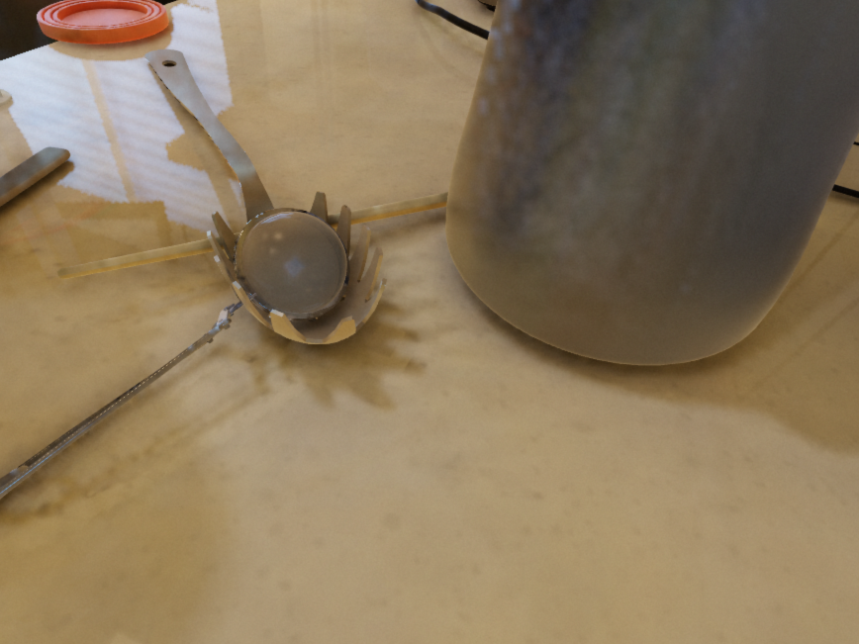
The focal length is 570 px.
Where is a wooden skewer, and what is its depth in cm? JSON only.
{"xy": [168, 253], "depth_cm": 22.9}
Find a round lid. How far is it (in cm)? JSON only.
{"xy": [126, 10], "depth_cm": 47.3}
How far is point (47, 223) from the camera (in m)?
0.271
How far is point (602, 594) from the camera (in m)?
0.171
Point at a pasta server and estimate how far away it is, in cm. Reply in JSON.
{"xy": [358, 296], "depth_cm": 23.2}
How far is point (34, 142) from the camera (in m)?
0.320
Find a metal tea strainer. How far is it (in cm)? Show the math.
Location: (310, 280)
Edge pixels: (233, 264), (349, 264)
Span in pixels = 349 - 233 = 116 px
Actual span ≈ 4.4 cm
Distance = focal length * actual span / span in pixels = 570 * 4.4 / 116 = 21.6 cm
